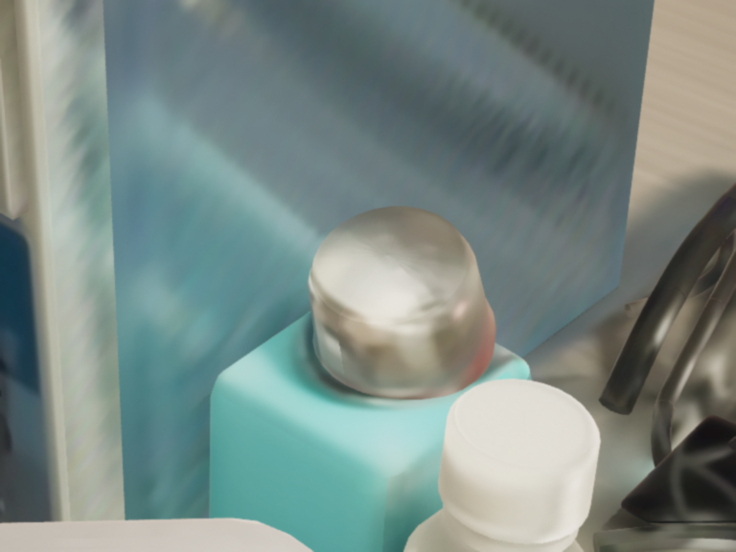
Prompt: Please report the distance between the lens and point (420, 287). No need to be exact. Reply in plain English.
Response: Relative to the camera, point (420, 287) sits at a depth of 17 inches.

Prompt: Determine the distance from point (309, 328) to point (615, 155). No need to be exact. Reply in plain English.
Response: distance from point (309, 328) to point (615, 155) is roughly 5 inches

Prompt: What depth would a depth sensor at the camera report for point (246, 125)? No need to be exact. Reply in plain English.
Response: The estimated depth of point (246, 125) from the camera is 17 inches.

